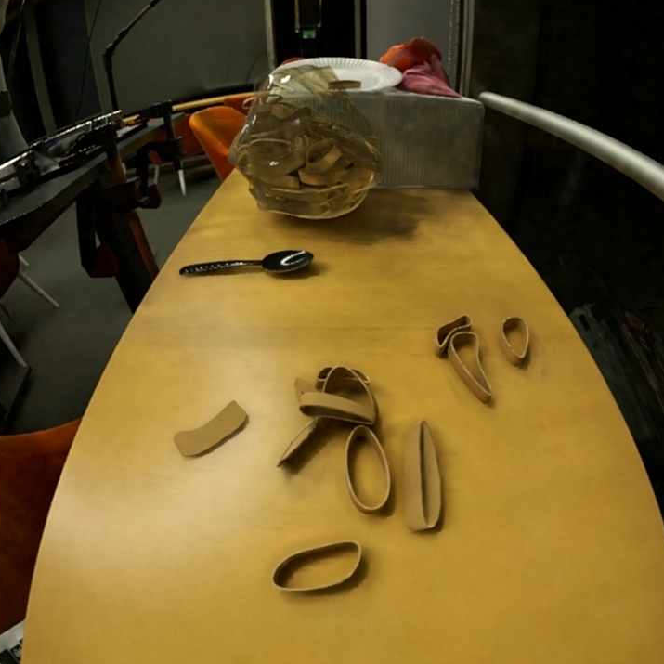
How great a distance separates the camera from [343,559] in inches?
6.30

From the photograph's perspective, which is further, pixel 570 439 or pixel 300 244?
pixel 300 244

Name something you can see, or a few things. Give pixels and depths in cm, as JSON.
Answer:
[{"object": "rubber band pack", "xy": [326, 155], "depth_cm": 33.1}, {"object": "scattered rubber bands", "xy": [325, 401], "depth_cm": 20.7}]

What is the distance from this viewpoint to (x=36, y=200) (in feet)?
0.84

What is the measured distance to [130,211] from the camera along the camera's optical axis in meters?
0.40

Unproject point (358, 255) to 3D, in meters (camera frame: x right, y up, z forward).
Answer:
(0.029, 0.086, 0.375)

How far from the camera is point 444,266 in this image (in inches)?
14.17

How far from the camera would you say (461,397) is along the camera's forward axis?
0.776ft

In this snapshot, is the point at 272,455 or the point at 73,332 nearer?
the point at 272,455

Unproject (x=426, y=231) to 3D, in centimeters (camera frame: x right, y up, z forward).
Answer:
(12.4, 13.1, 41.8)

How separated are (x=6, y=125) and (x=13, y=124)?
21mm

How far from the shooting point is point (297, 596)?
144 millimetres

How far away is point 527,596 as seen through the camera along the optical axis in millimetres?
131

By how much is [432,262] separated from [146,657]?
42.7 centimetres

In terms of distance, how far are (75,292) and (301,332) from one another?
79.52 inches

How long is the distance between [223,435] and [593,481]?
267 millimetres

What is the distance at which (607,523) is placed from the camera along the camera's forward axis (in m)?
0.15

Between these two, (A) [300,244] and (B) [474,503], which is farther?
(A) [300,244]
